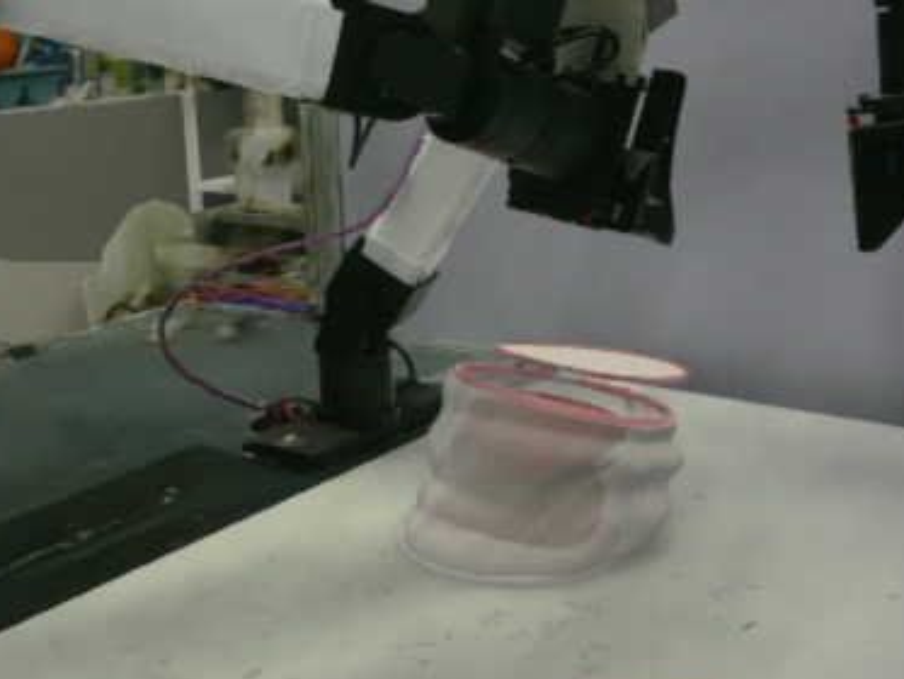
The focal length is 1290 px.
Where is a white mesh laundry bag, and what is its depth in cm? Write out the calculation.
Location: (493, 476)
Endpoints: (426, 452), (668, 478)
Size in pixels = √((668 - 426)² + (478 - 452)²) = 243 px
Physical size ≈ 15.6 cm
Depth = focal length · physical size / size in pixels = 1290 · 15.6 / 243 = 82.8 cm
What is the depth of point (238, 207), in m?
1.98
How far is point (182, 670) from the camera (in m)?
0.71
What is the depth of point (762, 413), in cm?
109.4
